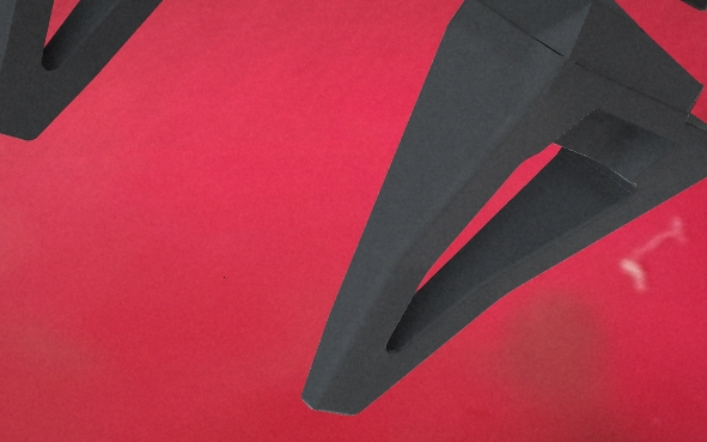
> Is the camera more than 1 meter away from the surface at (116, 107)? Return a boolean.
True
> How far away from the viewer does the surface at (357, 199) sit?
Around 1.43 meters.
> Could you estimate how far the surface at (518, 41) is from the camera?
Around 0.36 meters.
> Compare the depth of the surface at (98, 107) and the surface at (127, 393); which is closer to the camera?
The surface at (127, 393).
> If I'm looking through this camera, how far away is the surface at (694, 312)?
Around 1.30 meters.
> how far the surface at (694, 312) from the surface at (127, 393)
Around 0.31 meters.
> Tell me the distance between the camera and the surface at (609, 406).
Around 1.25 meters.
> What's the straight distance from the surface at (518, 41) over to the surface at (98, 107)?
Around 1.21 meters.
